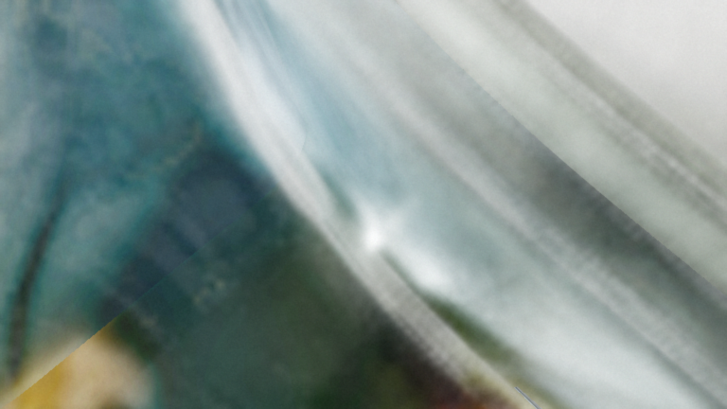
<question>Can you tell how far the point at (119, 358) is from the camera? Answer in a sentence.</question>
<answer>The scene depth at the point at (119, 358) is 10.4 centimeters.</answer>
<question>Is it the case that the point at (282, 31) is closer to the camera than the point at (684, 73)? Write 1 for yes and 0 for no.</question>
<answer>0</answer>
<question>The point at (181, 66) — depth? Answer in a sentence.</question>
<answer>From the lens, the point at (181, 66) is about 9.5 centimeters away.</answer>
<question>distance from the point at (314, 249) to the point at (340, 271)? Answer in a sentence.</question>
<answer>The point at (314, 249) and the point at (340, 271) are 0.7 centimeters apart.</answer>
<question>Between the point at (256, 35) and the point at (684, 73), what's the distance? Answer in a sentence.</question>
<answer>From the point at (256, 35) to the point at (684, 73) it is 6.5 centimeters.</answer>
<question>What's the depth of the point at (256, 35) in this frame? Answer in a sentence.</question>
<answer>The depth of the point at (256, 35) is 8.6 centimeters.</answer>
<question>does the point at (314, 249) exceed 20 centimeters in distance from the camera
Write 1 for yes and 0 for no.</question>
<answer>0</answer>
